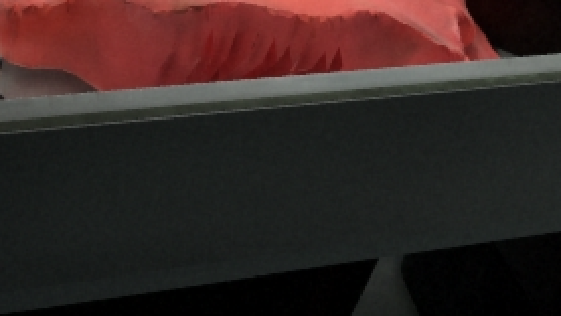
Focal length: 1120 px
[request] Tell me how far into the scene pixel (476, 278) sits, measured from the camera.
[reply] 1552 mm
[request] I want to know how far pixel (539, 201) is from the camera.
[reply] 600 mm
[request] Depth order question: does pixel (472, 156) come after pixel (452, 308) going away from the camera?
[reply] no
[request] what's the real distance pixel (553, 191) to pixel (181, 221)
[reply] 209 mm
